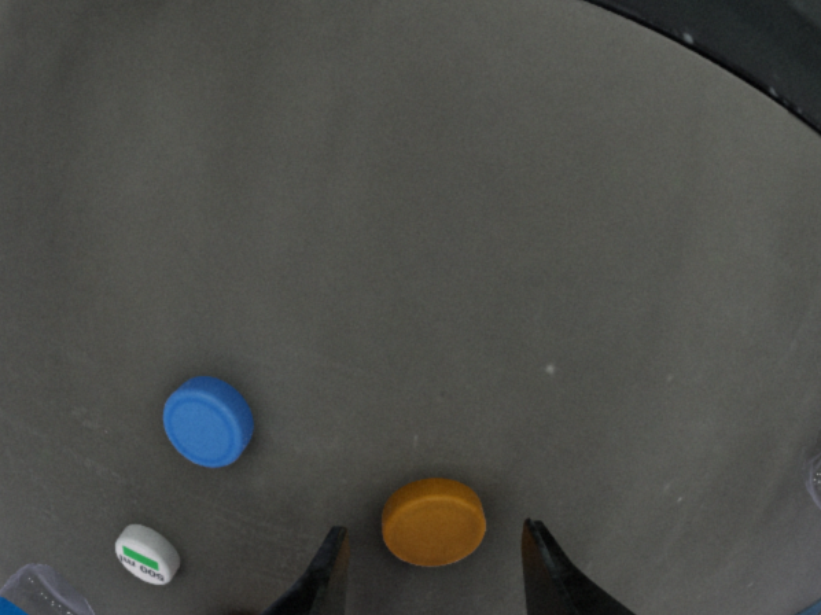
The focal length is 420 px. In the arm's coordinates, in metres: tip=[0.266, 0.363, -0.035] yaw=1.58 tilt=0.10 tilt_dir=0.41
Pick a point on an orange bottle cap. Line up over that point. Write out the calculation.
Orange bottle cap: at (418, 523)
Where the gripper would land: (430, 523)
Gap right in the image ≈ -0.005 m
Gap up in the image ≈ 0.000 m
Image right, in the arm's axes = (cos(yaw), sin(yaw)) = (cos(1.58), sin(1.58)) = (-0.009, 1.000)
Image up, in the arm's axes = (-sin(yaw), cos(yaw)) = (-1.000, -0.009)
Move = gap right × image right + gap up × image up = -0.005 × (-0.009, 1.000) + 0.000 × (-1.000, -0.009) = (0.000, -0.005) m
Goal = tip + move = (0.266, 0.363) + (0.000, -0.005) = (0.266, 0.358) m
Distance to move = √(0.000² + (-0.005)²) = 0.005 m
Lined up before moving (within 0.02 m)? 0.005 < 0.02, so yes
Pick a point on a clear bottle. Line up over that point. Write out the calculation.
Clear bottle: at (65, 588)
Where the gripper would land: (430, 523)
Gap right in the image ≈ -0.223 m
Gap up in the image ≈ -0.105 m
Image right, in the arm's axes = (cos(yaw), sin(yaw)) = (cos(1.58), sin(1.58)) = (-0.009, 1.000)
Image up, in the arm's axes = (-sin(yaw), cos(yaw)) = (-1.000, -0.009)
Move = gap right × image right + gap up × image up = -0.223 × (-0.009, 1.000) + (-0.105) × (-1.000, -0.009) = (0.107, -0.222) m
Goal = tip + move = (0.266, 0.363) + (0.107, -0.222) = (0.373, 0.141) m
Distance to move = √(0.107² + (-0.222)²) = 0.246 m
Lined up before moving (within 0.02 m)? 0.246 ≥ 0.02, so no
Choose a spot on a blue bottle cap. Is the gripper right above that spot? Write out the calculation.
Blue bottle cap: at (210, 438)
Where the gripper would land: (430, 523)
Gap right in the image ≈ -0.078 m
Gap up in the image ≈ 0.035 m
Image right, in the arm's axes = (cos(yaw), sin(yaw)) = (cos(1.58), sin(1.58)) = (-0.009, 1.000)
Image up, in the arm's axes = (-sin(yaw), cos(yaw)) = (-1.000, -0.009)
Move = gap right × image right + gap up × image up = -0.078 × (-0.009, 1.000) + 0.035 × (-1.000, -0.009) = (-0.034, -0.078) m
Goal = tip + move = (0.266, 0.363) + (-0.034, -0.078) = (0.232, 0.285) m
Distance to move = √((-0.034)² + (-0.078)²) = 0.085 m
Lined up (within 0.02 m)? 0.085 ≥ 0.02, so no
